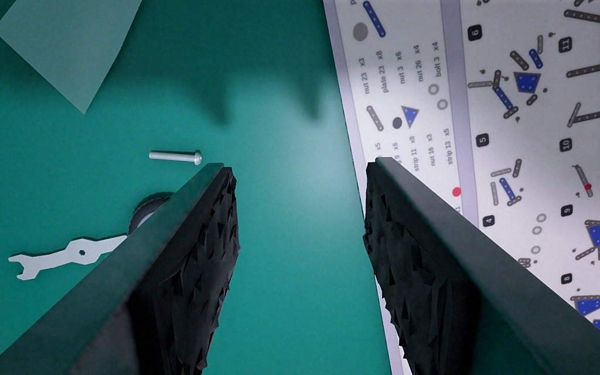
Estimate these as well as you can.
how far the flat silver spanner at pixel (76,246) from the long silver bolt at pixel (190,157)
~7.2 centimeters
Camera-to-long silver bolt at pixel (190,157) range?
~16.3 centimeters
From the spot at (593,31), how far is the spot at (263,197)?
~15.2 centimeters
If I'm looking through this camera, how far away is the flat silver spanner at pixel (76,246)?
~17.8 centimeters
